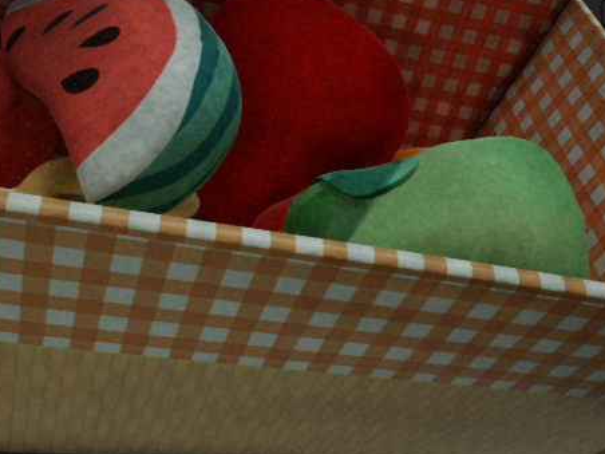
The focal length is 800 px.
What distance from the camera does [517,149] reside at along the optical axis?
0.210 m

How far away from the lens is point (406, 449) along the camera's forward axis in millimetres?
233

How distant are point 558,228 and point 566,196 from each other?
0.43 inches

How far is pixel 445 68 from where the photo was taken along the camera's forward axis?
1.073ft

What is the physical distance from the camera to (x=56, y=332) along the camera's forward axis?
6.68 inches

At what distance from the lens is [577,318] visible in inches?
6.91

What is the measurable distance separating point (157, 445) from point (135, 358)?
0.047m

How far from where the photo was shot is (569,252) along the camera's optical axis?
7.90 inches

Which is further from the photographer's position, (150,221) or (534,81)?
(534,81)

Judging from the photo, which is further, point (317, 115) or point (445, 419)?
point (317, 115)

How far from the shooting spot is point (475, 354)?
187 millimetres

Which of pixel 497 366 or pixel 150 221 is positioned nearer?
pixel 150 221

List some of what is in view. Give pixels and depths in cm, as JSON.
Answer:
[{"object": "watermelon plush toy", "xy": [176, 85], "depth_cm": 19.2}]

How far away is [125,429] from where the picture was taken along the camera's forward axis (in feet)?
0.680

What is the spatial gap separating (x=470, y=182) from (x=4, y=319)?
0.114m

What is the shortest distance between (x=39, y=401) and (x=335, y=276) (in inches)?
3.32

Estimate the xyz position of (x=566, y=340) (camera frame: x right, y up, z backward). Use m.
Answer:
(0.061, -0.026, -0.184)

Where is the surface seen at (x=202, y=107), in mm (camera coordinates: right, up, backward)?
(-24, 29, -195)
